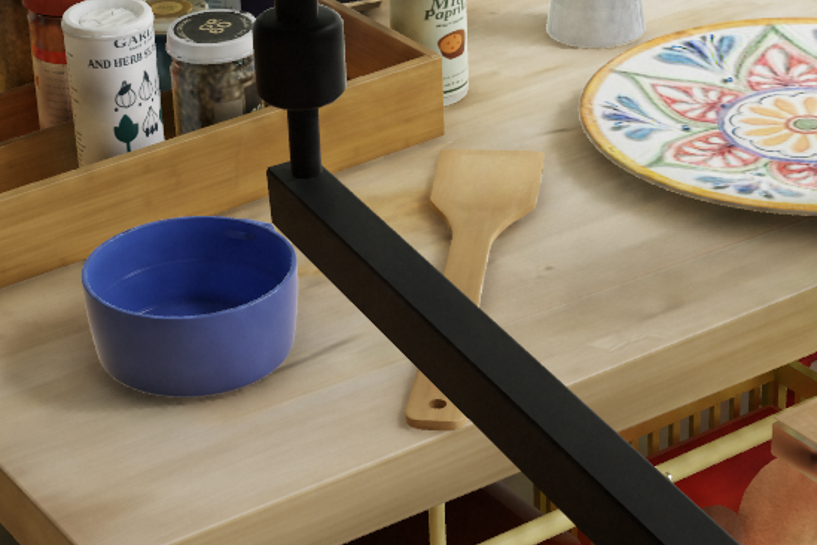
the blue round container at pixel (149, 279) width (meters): 0.10
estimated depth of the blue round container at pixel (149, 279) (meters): 1.19
